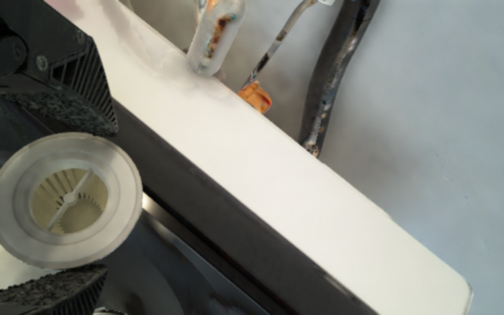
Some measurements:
To center the gripper on the black hose at 330,80, go left or right? -> The black hose at 330,80 lies to the gripper's right.
To center the gripper on the grey power cord, go left or right? -> The grey power cord lies to the gripper's right.
Given the gripper's current pointing direction, how far ahead of the fingertips is the black hose at 330,80 in cm? Round it. -> The forward distance from the fingertips along the gripper's axis to the black hose at 330,80 is 33cm.
Forward distance along the tool axis, fingertips to the grey power cord in cm? Round it. -> The along-axis distance from the fingertips to the grey power cord works out to 24cm.
From the gripper's perspective, how far above or below its aim is the grey power cord in cm? Round it. -> From the hand camera's perspective, the grey power cord is offset from the gripper centerline by 18cm up.
In the wrist camera, up or down from the end effector centerline, how far is the black hose at 330,80 in cm? Round it. -> Looking through the wrist camera, the vertical separation between the gripper's forward line and the black hose at 330,80 is 16cm up.
